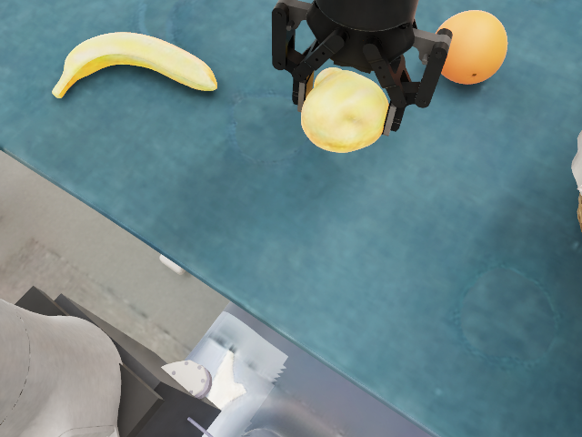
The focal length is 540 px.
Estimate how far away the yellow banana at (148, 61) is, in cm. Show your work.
Real span ≈ 16.0 cm
Edge pixels: (64, 66), (200, 59)
Span in pixels = sqrt((200 - 64)^2 + (66 - 59)^2) = 136 px
Depth = focal length * real span / span in pixels = 540 * 16.0 / 136 = 63.5 cm
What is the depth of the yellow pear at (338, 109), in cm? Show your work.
Real span ≈ 7.2 cm
Edge pixels: (307, 94), (381, 132)
Span in pixels = sqrt((381 - 307)^2 + (132 - 94)^2) = 83 px
Depth = focal length * real span / span in pixels = 540 * 7.2 / 83 = 46.8 cm
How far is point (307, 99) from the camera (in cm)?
46.8
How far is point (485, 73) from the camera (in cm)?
57.1
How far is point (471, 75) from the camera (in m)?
0.57
